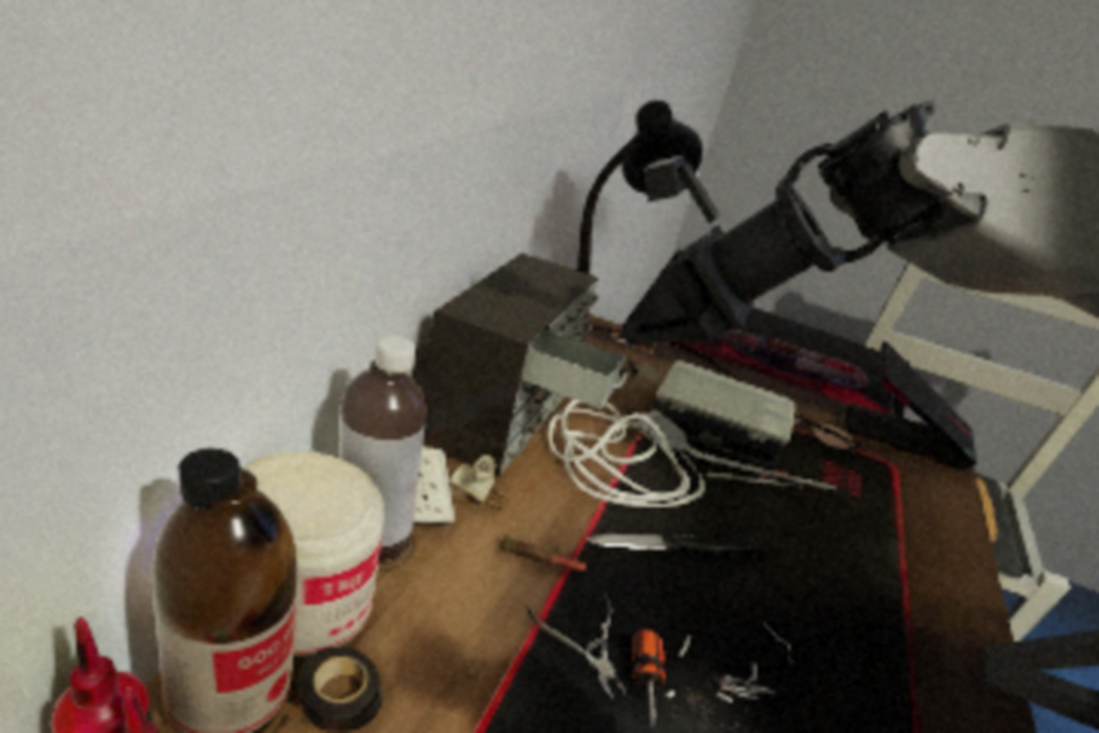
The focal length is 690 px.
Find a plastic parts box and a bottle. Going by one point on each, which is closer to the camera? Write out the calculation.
Plastic parts box: at (770, 432), depth ≈ 79.2 cm
Bottle: at (389, 450), depth ≈ 52.4 cm
Comparison: 52.4 < 79.2
Closer to the camera: bottle
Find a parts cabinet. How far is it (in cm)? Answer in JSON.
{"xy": [526, 313], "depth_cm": 68.6}
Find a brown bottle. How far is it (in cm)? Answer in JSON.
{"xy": [221, 618], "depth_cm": 36.8}
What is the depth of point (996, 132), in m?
0.445
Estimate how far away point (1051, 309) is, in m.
1.436
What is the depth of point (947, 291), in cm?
186.3
